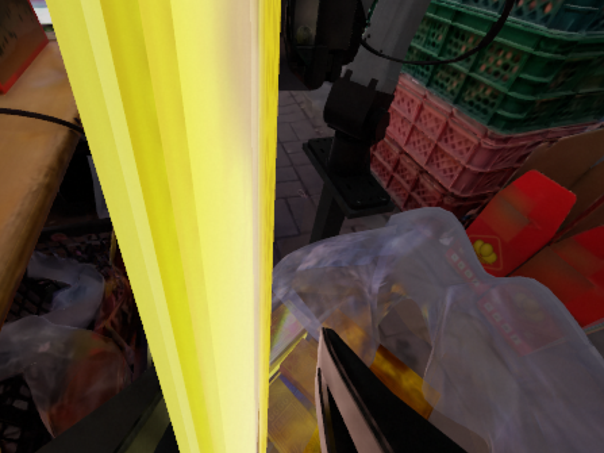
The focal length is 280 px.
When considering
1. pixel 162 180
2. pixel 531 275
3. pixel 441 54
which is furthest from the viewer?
pixel 441 54

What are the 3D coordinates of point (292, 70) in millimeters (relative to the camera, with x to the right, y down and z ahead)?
(-6, -61, 110)

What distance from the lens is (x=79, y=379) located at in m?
0.397

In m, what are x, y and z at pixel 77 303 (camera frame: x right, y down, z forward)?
(-0.503, 0.170, 0.538)

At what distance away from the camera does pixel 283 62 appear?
0.096m

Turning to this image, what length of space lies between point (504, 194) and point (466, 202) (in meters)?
0.112

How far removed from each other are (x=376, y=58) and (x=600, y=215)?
531 mm

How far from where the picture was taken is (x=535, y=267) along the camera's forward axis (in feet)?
2.148

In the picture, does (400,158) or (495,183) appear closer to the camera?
(495,183)

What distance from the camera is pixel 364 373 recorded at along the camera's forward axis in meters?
0.070

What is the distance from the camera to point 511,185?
27.31 inches

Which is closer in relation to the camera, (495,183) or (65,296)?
(65,296)

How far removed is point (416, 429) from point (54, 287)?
2.908ft

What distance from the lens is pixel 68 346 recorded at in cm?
40.7

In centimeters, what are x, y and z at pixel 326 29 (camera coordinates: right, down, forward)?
(0.9, -9.9, 14.3)

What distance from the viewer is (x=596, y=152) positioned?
756 millimetres

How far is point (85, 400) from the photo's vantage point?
0.389m

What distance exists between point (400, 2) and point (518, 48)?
39.8 cm

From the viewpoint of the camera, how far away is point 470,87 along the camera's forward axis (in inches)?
28.04

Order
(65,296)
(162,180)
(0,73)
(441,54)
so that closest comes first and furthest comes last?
(162,180)
(0,73)
(65,296)
(441,54)

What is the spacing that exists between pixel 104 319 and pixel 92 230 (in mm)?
220

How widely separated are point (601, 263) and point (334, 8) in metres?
0.666

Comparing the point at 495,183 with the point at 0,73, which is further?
the point at 495,183
